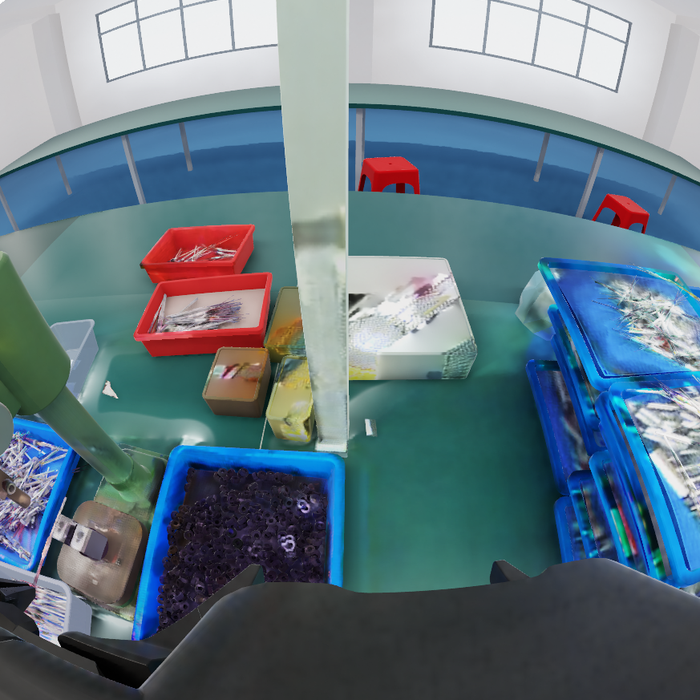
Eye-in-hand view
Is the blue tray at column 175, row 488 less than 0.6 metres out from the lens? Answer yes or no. Yes.
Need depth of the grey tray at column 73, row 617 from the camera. 0.244 metres.
